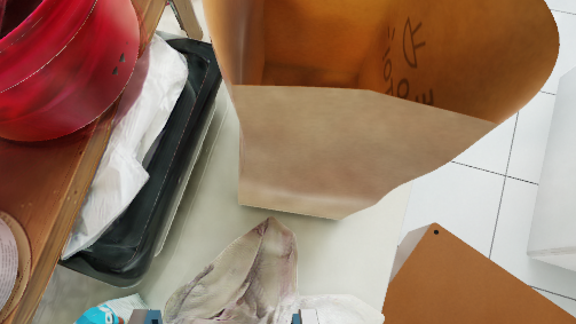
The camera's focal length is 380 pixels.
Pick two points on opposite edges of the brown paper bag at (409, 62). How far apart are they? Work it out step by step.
True size ≈ 17.6 cm
Endpoints: (217, 62), (556, 62)
Apparent size = 556 − 217 = 339 px
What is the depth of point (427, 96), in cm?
27.5
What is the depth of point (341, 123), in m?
0.204
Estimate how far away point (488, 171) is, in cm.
124.5
